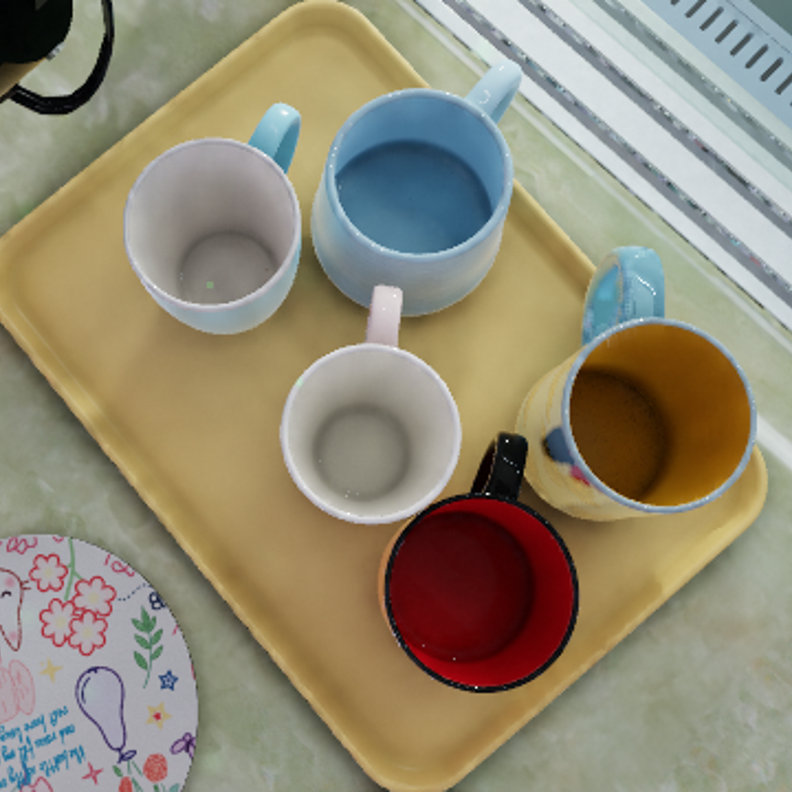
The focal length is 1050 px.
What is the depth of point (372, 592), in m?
0.558
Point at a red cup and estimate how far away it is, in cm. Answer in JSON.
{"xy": [454, 559], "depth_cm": 55.1}
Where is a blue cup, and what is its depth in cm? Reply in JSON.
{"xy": [405, 210], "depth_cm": 58.0}
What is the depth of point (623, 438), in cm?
55.9
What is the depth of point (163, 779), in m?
0.547
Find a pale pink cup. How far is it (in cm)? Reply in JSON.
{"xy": [359, 403], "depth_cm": 56.2}
